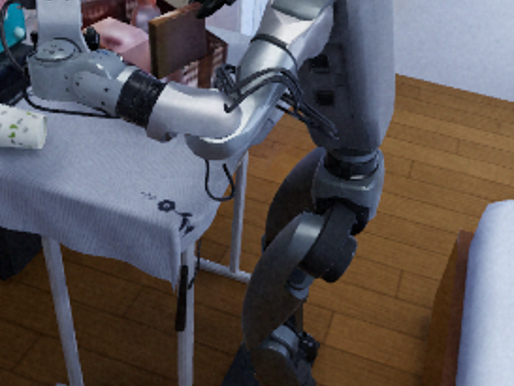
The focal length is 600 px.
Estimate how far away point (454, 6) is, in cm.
265.1
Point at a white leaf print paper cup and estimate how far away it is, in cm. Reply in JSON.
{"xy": [8, 130], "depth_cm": 89.4}
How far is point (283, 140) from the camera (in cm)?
235.6
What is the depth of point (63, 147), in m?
0.95
